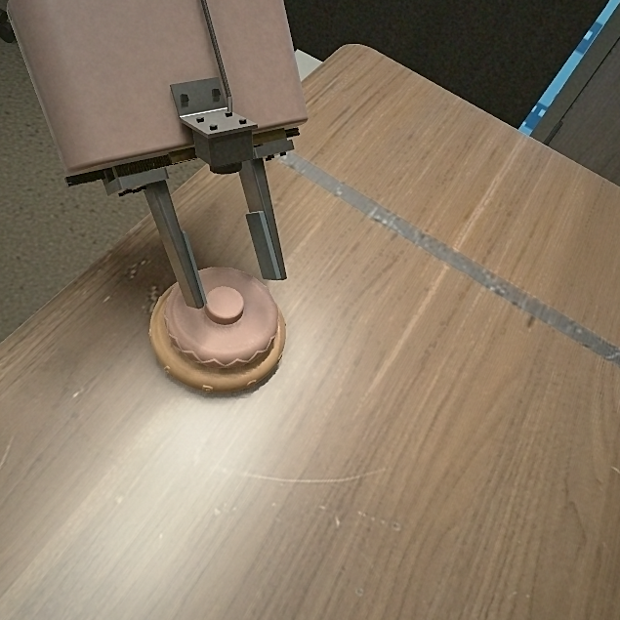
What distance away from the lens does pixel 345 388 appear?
1.330 ft

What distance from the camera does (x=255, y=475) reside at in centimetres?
35.8

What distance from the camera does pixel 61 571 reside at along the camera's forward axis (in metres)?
0.308

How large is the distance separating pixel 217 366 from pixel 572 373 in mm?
283

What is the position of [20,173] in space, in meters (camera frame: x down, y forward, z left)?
(-0.363, 1.528, 0.769)

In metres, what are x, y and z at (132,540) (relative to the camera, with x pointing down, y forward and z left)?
(0.129, 0.323, 0.100)

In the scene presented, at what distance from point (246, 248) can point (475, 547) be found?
0.875ft

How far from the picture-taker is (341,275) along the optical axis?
1.506 ft

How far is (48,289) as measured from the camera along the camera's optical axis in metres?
1.363

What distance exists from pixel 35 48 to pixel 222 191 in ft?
0.704

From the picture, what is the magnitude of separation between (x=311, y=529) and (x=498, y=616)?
0.122 meters

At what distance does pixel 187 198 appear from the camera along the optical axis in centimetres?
46.7

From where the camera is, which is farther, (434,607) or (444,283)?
(444,283)

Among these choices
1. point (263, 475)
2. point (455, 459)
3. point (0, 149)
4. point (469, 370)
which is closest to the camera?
point (263, 475)

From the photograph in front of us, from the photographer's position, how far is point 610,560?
0.379 metres

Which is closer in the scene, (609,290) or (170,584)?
(170,584)

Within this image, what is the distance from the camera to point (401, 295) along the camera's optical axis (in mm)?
462

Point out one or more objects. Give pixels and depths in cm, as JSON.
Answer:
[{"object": "pink stacking ring", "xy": [252, 321], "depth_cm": 37.6}]
